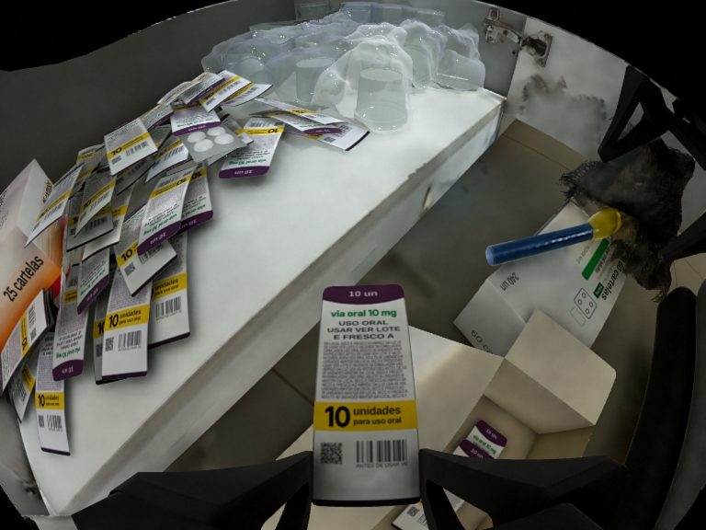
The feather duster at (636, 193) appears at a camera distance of 179 millimeters.
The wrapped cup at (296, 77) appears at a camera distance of 218 millimeters.
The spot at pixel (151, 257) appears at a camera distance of 154 millimeters.
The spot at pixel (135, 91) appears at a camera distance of 300 millimeters.
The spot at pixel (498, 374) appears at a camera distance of 201 millimeters.
